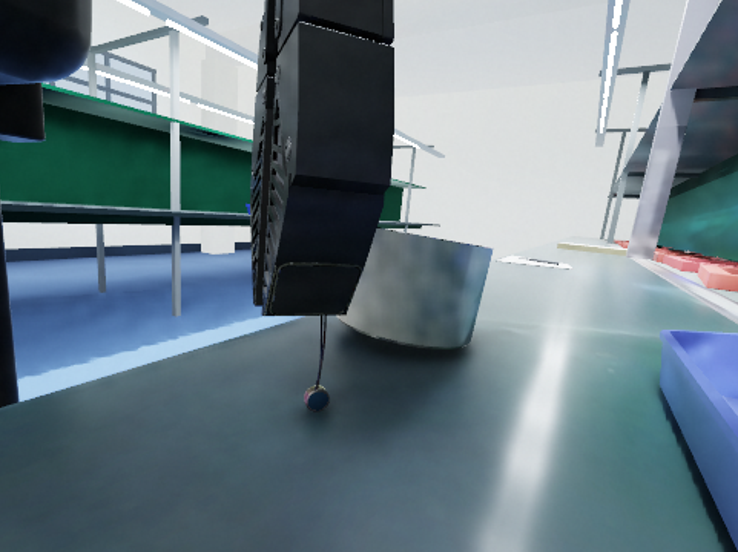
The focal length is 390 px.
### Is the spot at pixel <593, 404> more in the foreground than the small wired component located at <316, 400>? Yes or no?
No

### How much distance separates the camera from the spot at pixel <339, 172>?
93 millimetres

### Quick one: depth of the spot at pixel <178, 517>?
88 millimetres

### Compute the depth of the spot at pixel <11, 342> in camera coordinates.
373 millimetres

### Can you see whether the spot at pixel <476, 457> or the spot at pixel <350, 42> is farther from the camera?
The spot at pixel <476, 457>

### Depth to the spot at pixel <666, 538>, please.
102 millimetres

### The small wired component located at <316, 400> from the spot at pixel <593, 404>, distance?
125 millimetres

